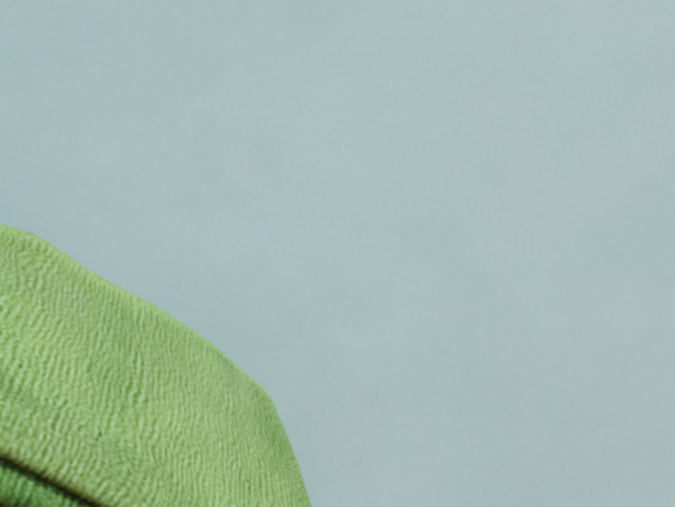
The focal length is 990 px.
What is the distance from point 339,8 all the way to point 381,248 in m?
0.11

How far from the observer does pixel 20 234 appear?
321 mm

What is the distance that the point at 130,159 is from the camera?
19.78 inches

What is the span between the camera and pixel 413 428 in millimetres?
489

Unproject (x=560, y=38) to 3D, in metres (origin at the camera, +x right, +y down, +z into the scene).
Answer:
(0.099, -0.095, 0.481)

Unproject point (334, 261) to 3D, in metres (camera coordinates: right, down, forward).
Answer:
(-0.002, 0.005, 0.492)

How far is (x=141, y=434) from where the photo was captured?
0.26 meters

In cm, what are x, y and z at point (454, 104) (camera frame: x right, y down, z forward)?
(5.3, -6.8, 48.6)

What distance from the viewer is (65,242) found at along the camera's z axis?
1.662 ft

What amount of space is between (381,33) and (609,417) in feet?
0.69

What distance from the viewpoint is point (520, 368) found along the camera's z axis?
484 mm

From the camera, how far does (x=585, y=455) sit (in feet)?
1.58

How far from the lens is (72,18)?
50.5 centimetres

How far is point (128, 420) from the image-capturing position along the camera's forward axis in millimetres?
262
